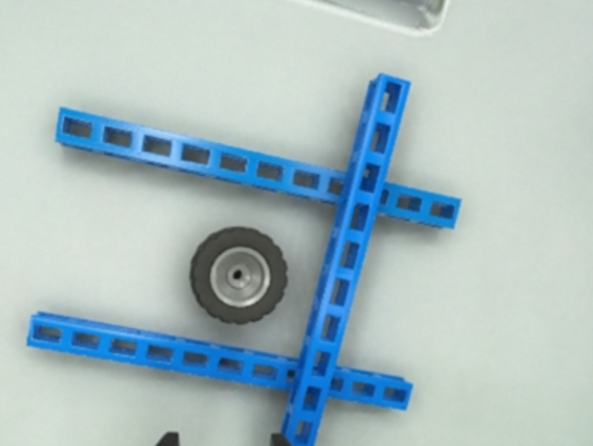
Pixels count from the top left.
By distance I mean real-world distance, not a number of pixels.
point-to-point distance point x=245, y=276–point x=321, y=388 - 1.7 in
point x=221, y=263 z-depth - 5.0 in
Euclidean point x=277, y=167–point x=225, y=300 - 1.8 in
